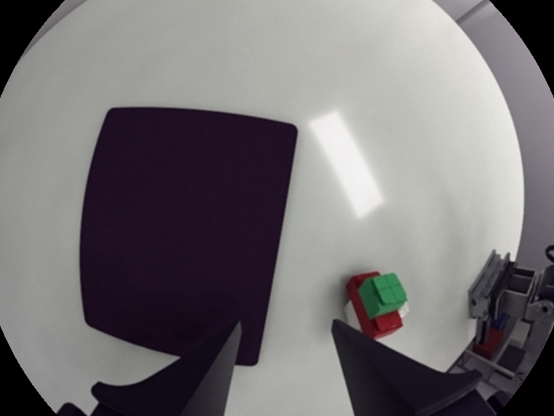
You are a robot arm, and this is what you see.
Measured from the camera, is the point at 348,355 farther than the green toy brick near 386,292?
no
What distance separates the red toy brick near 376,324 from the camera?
137 mm
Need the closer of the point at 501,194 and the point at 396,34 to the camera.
the point at 396,34
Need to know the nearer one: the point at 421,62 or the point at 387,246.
the point at 387,246
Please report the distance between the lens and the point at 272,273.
178 mm
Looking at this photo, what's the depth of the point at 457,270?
228 mm
